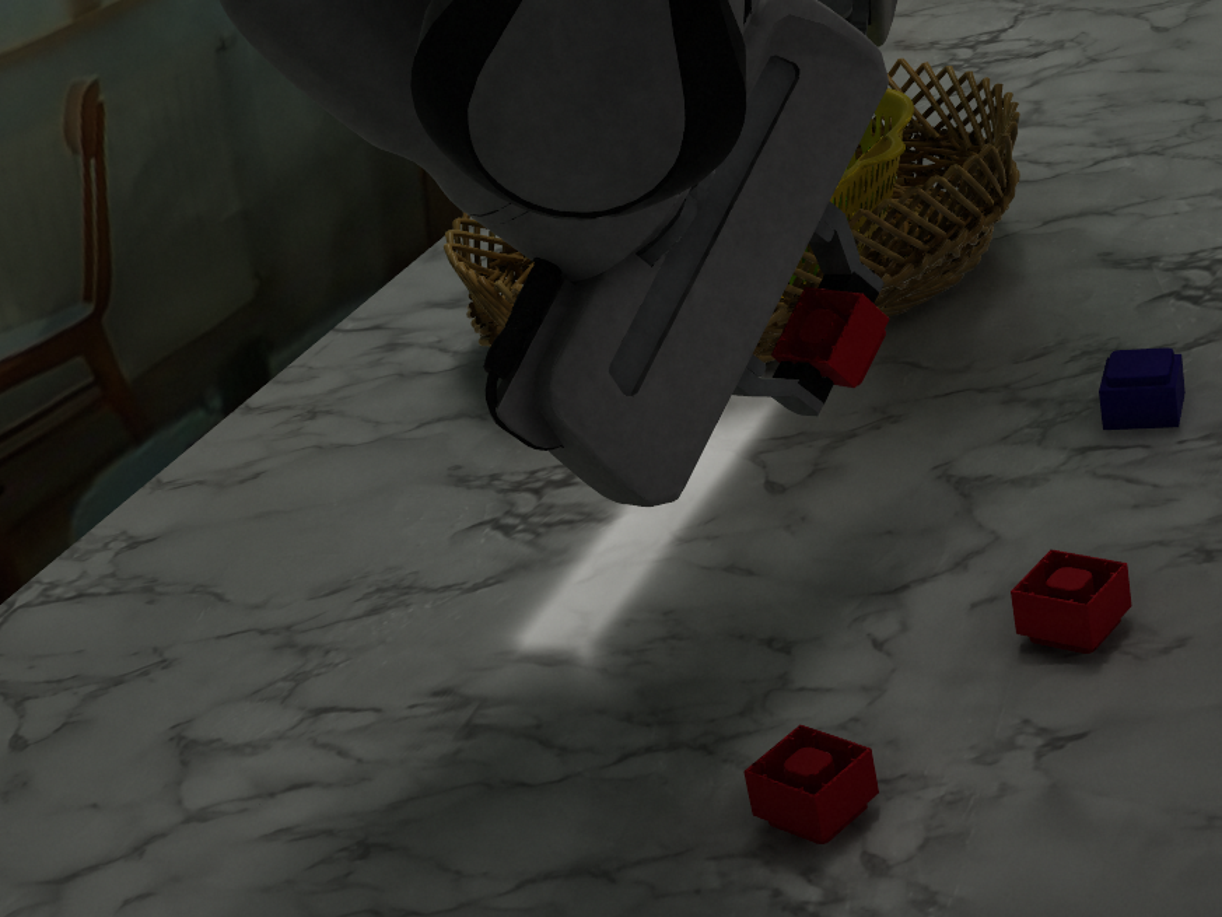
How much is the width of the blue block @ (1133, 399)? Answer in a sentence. I'd estimate 39 mm.
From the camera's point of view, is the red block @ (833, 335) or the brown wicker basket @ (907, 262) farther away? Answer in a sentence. The brown wicker basket lies farther out.
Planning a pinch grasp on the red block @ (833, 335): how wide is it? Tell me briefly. 37 mm
